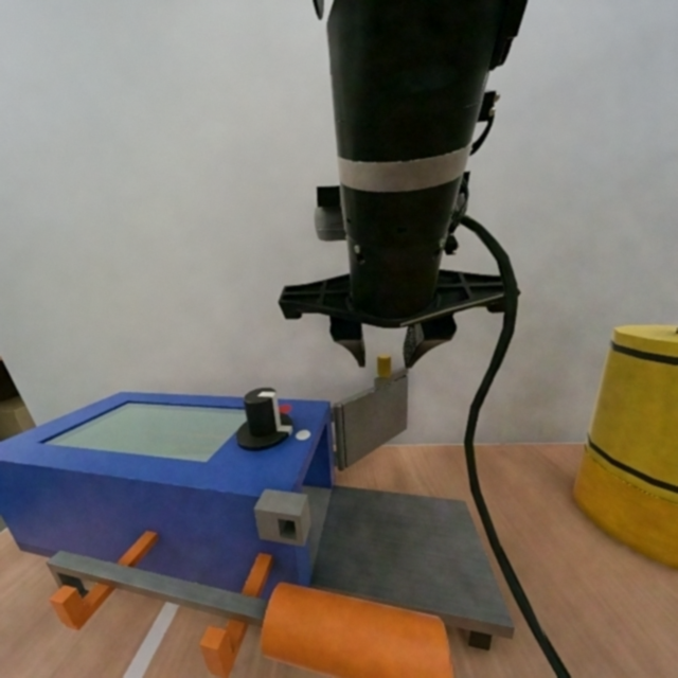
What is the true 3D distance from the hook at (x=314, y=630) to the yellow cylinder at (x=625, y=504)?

10.3 in

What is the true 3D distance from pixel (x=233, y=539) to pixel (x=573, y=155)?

17.0 in

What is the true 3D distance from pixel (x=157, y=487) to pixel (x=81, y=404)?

13.3 in

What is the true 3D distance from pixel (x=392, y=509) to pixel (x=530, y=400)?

9.4 in

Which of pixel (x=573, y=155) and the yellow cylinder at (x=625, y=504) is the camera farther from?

Pixel (x=573, y=155)

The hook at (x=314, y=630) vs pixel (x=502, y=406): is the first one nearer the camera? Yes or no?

Yes

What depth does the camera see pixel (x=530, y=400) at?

11.2 in

